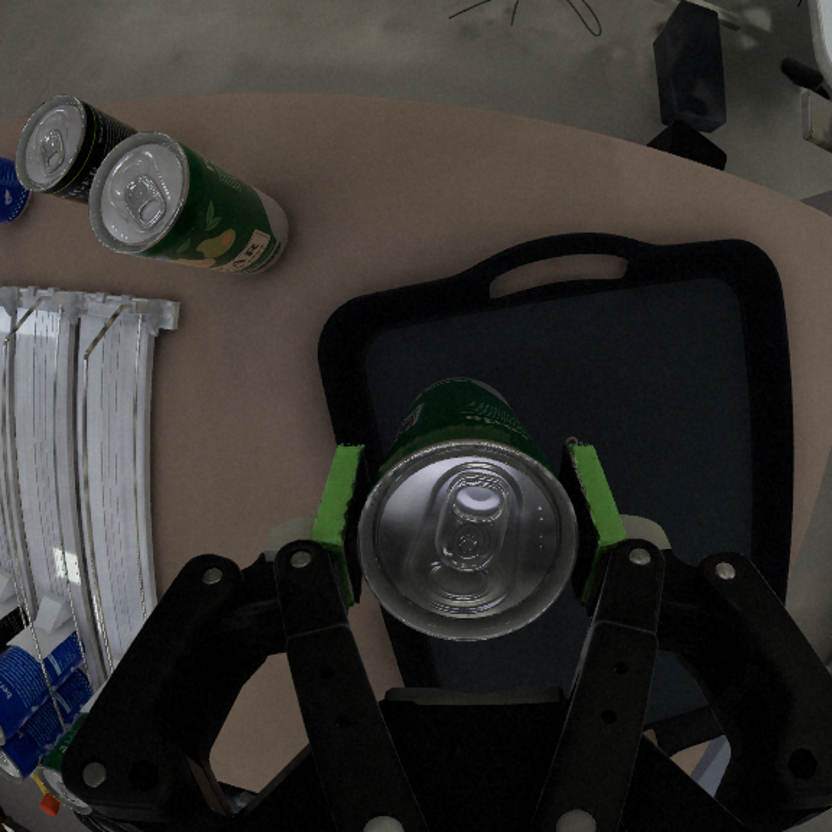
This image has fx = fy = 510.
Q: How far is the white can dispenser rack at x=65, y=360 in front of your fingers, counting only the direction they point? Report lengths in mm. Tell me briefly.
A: 155 mm along the approach axis.
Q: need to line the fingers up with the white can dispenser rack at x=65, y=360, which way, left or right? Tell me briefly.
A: Left, that's it.
